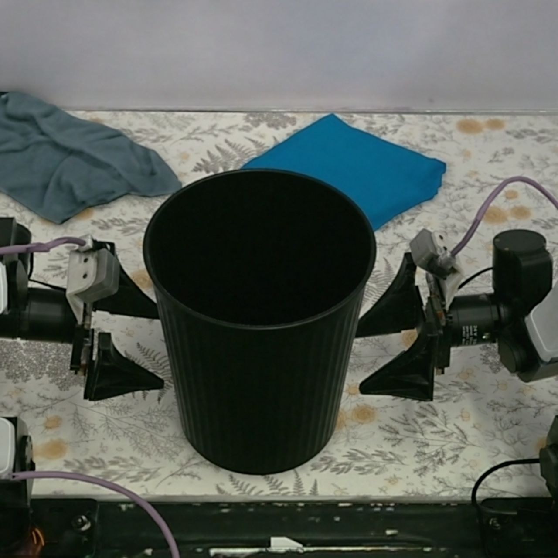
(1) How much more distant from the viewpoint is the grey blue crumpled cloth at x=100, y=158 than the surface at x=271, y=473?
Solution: 37 cm farther.
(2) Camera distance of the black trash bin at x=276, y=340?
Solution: That's 111 cm.
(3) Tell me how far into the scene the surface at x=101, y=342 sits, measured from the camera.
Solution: Its depth is about 115 cm.
